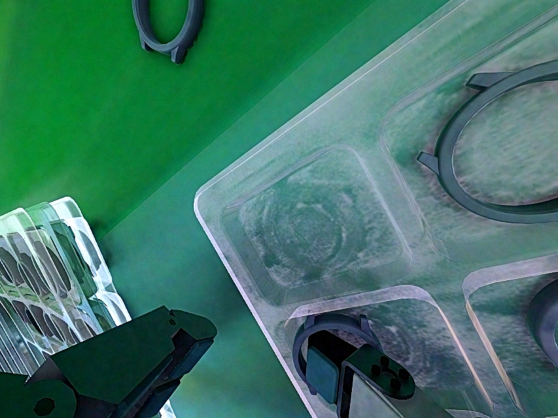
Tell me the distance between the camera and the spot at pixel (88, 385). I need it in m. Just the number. 0.055
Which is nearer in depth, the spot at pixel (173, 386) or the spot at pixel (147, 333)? spot at pixel (147, 333)
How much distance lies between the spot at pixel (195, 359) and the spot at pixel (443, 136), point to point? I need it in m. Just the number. 0.153
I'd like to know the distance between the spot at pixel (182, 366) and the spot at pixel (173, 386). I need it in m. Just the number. 0.022
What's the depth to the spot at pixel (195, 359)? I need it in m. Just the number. 0.114
